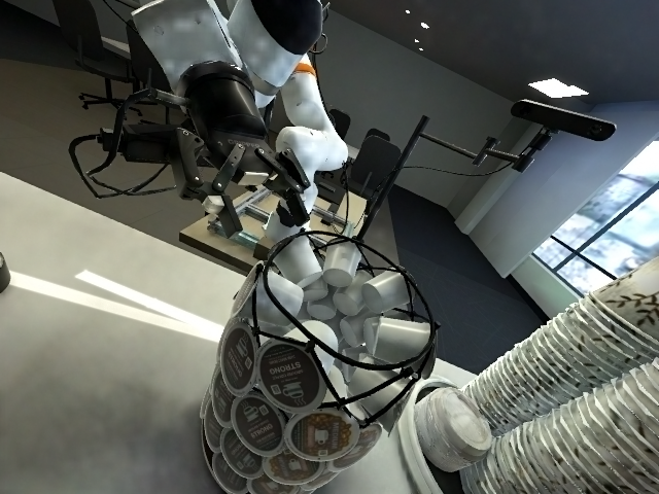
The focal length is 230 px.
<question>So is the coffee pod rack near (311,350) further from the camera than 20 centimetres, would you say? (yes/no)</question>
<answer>no</answer>
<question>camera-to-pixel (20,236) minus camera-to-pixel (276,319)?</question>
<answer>21.1 centimetres</answer>
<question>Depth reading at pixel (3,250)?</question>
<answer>36.5 centimetres</answer>
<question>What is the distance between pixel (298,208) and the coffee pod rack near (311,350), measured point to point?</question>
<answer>18.8 centimetres</answer>
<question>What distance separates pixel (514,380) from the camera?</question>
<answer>33.1 centimetres</answer>
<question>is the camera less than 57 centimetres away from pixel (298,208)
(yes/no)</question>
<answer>yes</answer>
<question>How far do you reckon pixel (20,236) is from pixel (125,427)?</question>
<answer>39.4 centimetres</answer>
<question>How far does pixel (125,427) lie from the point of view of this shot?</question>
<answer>26.5 centimetres</answer>
